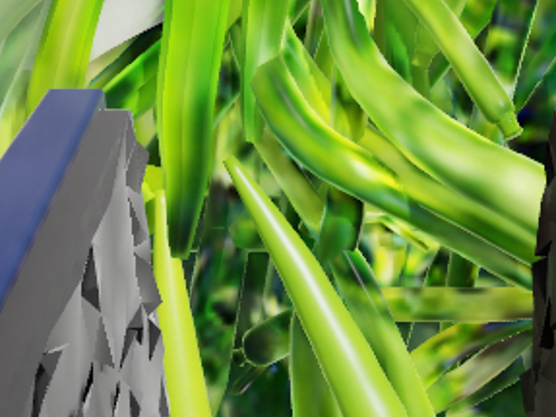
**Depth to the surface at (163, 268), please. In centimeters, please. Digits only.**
20.6

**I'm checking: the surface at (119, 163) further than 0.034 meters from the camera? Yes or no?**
Yes

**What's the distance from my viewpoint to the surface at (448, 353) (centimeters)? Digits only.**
21.9

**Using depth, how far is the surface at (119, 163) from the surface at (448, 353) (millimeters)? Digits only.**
156

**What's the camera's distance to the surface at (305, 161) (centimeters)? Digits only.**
19.8

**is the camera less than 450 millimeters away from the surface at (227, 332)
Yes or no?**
Yes

